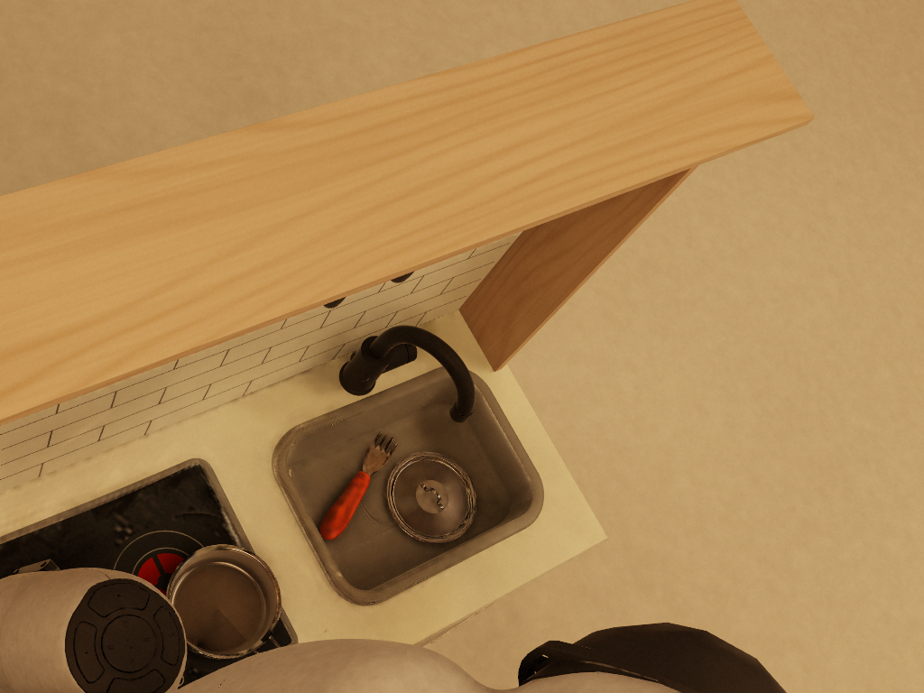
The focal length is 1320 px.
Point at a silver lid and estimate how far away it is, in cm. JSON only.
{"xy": [414, 494], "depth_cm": 132.4}
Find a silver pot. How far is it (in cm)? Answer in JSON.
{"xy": [210, 586], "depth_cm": 114.4}
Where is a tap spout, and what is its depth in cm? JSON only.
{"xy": [439, 349], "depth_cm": 115.8}
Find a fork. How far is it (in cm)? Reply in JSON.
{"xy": [349, 505], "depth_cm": 128.2}
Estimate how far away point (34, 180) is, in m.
2.00
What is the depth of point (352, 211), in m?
0.75
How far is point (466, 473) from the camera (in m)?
1.35
